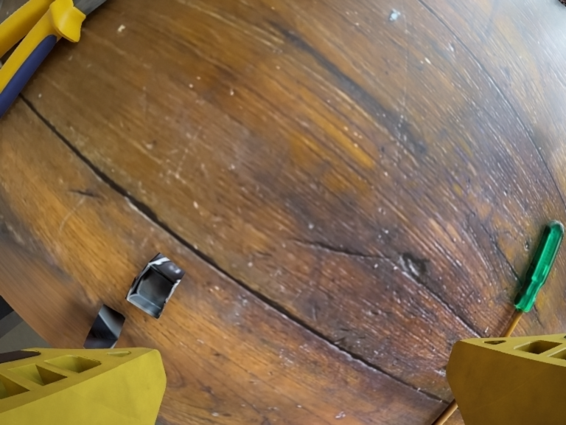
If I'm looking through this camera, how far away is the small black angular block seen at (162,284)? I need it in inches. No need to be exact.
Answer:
The distance from the camera to the small black angular block seen at (162,284) is 5 inches.
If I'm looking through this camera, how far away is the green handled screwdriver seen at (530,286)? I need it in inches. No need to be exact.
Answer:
The distance from the camera to the green handled screwdriver seen at (530,286) is 6 inches.
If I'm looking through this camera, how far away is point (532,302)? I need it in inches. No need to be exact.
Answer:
The distance from the camera to point (532,302) is 6 inches.
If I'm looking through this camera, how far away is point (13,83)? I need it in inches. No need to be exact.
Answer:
The distance from the camera to point (13,83) is 4 inches.
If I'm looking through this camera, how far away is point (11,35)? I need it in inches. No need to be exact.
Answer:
The distance from the camera to point (11,35) is 4 inches.
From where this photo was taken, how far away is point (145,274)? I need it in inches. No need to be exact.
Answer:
From the lens, point (145,274) is about 5 inches away.
